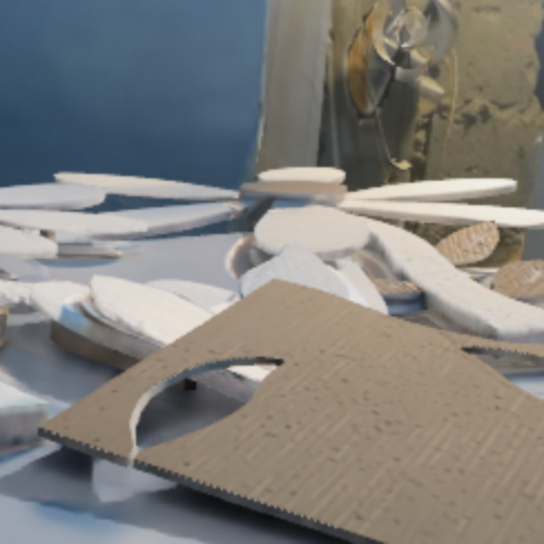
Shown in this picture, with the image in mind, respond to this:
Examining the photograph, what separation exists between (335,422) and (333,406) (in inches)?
0.59

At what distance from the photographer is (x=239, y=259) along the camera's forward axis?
901 mm

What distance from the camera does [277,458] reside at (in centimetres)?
45.4

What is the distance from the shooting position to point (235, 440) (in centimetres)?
46.6

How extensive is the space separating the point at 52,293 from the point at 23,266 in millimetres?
177

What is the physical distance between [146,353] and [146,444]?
88mm

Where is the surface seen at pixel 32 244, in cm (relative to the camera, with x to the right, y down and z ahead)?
(-17.1, -1.9, 78.5)

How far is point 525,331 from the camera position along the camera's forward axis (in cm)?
66.4

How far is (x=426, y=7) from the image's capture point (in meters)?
1.683

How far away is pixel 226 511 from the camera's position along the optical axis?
437 mm

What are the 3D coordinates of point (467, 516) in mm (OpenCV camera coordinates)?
(77, 97, 419)

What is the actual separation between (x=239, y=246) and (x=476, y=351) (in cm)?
41.1

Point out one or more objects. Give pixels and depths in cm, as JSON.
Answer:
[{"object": "brown foam board cutout", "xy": [433, 464], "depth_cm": 45.5}]

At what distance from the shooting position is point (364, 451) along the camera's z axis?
1.518 feet

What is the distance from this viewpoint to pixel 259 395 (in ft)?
1.661
